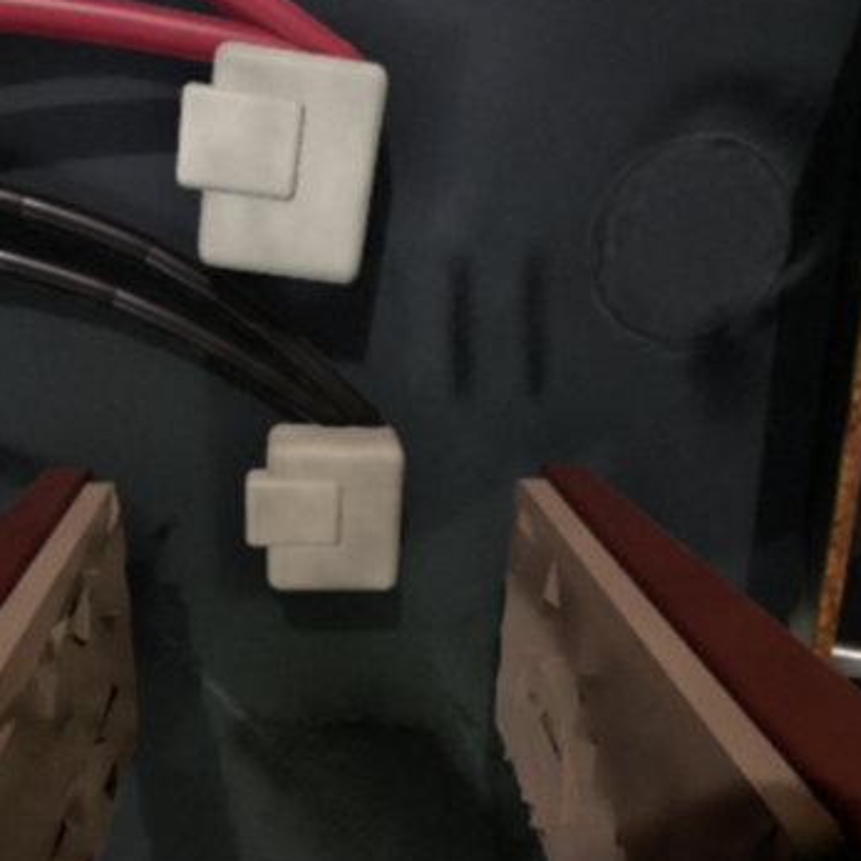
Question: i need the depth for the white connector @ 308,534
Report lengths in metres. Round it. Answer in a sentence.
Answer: From where the picture was taken, the white connector @ 308,534 is about 0.07 m away.

